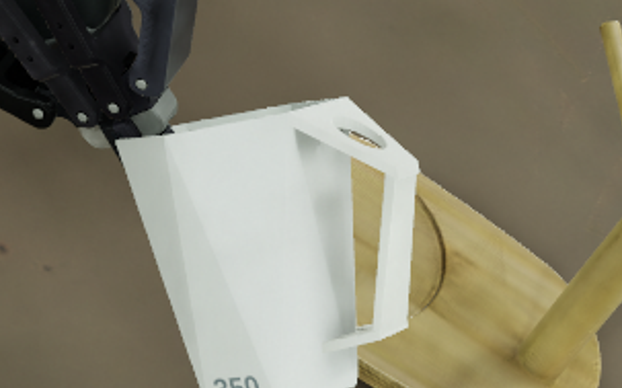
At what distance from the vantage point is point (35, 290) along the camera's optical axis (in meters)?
0.917

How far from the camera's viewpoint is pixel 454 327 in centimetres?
97.7

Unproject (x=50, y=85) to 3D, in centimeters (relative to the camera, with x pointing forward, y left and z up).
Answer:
(75.2, 9.6, 4.0)

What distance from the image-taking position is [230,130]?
71.7 centimetres

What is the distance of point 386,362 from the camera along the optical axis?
37.18 inches

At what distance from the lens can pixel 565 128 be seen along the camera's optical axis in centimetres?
112.8

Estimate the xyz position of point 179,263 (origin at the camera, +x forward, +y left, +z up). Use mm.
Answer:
(735, 47, -25)

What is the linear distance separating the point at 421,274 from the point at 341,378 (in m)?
0.259

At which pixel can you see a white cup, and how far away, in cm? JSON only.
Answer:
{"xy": [228, 261], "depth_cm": 72.4}

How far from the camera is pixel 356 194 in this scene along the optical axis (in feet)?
3.332

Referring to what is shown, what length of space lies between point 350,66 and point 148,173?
1.200 feet

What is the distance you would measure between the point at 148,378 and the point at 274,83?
0.212 metres

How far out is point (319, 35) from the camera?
43.13 inches

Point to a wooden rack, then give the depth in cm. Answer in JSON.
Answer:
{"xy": [528, 374], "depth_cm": 97.6}

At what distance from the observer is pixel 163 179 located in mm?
728

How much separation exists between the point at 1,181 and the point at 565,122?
34.2 cm
